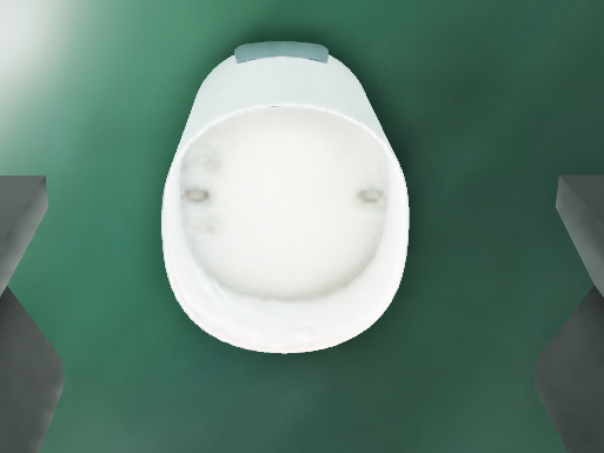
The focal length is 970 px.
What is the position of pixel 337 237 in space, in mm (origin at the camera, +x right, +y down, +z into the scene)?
(4, 1, 121)

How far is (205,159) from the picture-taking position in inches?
4.60

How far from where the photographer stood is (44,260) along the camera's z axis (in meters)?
0.15

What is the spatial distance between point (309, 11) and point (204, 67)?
1.7 centimetres

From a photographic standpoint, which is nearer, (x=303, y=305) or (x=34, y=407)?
(x=34, y=407)

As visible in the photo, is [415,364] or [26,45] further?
[415,364]

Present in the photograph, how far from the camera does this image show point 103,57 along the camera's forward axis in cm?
13.5

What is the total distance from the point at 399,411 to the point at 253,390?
2.4 cm

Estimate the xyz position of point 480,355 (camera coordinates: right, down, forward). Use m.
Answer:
(0.028, 0.020, 0.155)

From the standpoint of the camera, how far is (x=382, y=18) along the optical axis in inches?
5.31

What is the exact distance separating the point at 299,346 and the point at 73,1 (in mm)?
58

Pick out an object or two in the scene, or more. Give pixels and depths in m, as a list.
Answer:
- white casing (238, 257): 0.122 m

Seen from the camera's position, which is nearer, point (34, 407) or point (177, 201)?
point (34, 407)

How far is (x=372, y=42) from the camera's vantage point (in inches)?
5.35

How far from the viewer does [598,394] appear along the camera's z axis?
8.2 cm

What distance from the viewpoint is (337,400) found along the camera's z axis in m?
0.16

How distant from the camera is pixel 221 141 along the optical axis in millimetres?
116

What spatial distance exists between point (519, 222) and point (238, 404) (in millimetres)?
53
